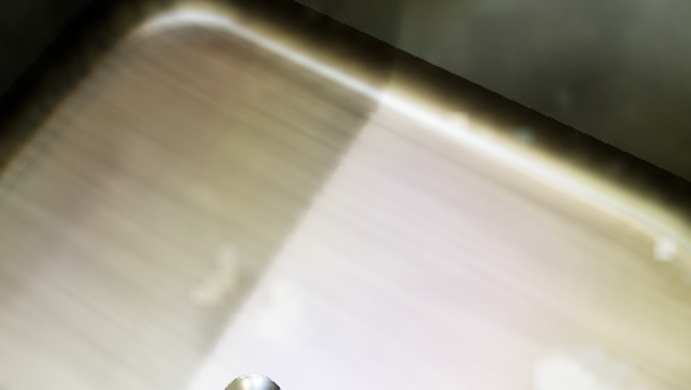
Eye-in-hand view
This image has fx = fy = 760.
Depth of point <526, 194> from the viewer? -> ~361 millimeters.
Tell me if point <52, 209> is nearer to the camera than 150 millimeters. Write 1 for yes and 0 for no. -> 0
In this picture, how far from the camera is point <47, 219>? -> ~326 millimeters.
